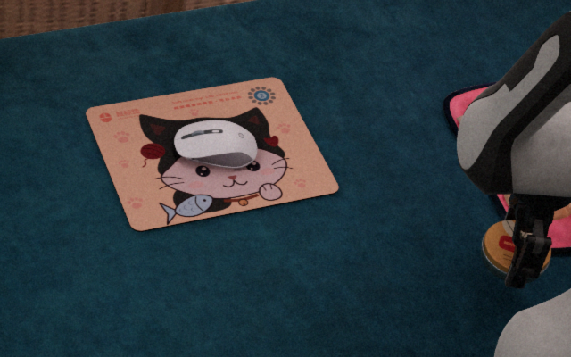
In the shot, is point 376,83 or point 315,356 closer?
point 315,356

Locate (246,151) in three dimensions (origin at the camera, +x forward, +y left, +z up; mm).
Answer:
(1764, 46, 32)

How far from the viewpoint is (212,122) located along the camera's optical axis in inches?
70.07

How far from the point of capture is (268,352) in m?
1.595

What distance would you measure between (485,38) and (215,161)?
46.2cm

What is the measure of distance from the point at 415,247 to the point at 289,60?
13.12 inches

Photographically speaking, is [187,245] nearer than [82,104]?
Yes

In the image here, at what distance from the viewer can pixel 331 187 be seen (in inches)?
69.74

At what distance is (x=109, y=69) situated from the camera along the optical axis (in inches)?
73.24

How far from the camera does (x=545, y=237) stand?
1.546 metres

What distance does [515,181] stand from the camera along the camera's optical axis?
4.508 ft

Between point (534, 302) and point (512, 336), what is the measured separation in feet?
1.758

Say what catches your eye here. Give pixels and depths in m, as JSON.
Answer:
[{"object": "white mouse", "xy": [220, 151], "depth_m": 1.752}, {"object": "cartoon mousepad", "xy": [272, 121], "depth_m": 1.834}, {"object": "round tin", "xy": [487, 265], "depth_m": 1.645}]

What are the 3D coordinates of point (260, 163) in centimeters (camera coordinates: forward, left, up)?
(178.1, 3.0, 1.8)

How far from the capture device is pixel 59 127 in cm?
177.9

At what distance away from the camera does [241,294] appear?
5.395 ft

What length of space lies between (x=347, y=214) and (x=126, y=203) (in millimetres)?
258

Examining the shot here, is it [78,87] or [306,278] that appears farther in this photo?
[78,87]
